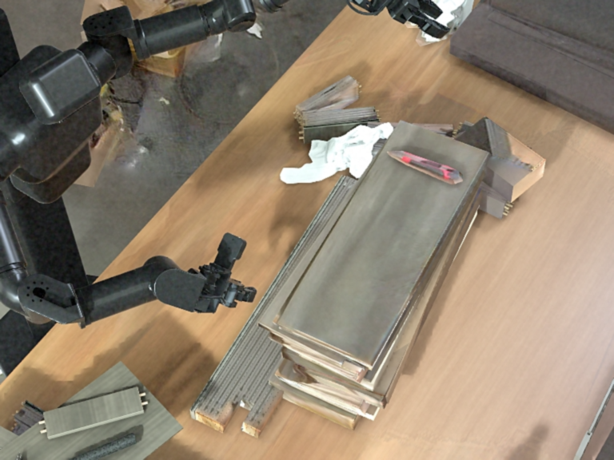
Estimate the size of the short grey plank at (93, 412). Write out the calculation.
Physical span: about 20.6 cm
Opposite edges: (45, 426), (140, 399)
Apparent span = sqrt((140 - 45)^2 + (426 - 399)^2) = 99 px
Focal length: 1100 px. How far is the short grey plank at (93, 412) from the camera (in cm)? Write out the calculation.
Depth = focal length * physical span / apparent span = 1100 * 20.6 / 99 = 228.9 cm
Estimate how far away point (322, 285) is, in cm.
244.3
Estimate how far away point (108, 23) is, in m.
2.452
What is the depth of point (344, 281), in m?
2.449
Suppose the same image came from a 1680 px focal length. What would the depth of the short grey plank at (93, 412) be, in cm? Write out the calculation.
Depth = focal length * physical span / apparent span = 1680 * 20.6 / 99 = 349.6 cm
